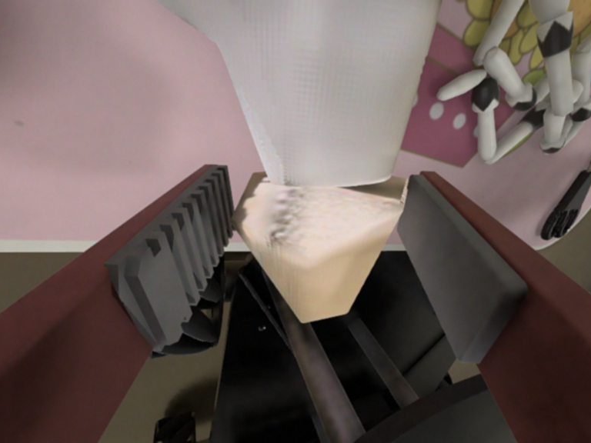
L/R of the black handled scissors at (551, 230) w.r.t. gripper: Right.
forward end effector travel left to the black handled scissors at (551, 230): 17.8cm.
